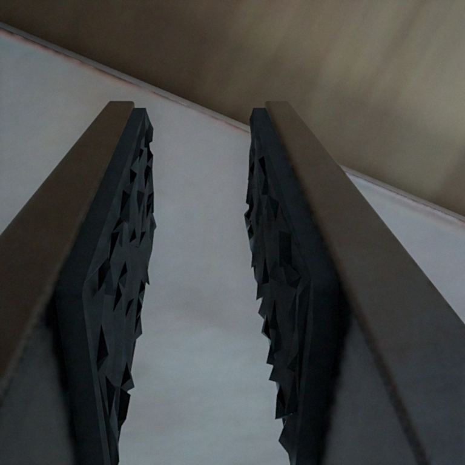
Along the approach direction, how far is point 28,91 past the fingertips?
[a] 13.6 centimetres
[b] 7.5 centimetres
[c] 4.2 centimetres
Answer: [c]
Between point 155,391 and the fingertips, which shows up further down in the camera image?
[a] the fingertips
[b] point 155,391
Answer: [b]
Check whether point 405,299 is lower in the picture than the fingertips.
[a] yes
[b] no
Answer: [a]
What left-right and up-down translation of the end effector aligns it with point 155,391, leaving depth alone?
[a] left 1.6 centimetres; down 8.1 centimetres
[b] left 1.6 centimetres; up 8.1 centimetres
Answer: [a]
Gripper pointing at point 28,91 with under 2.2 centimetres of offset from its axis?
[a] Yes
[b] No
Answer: [b]
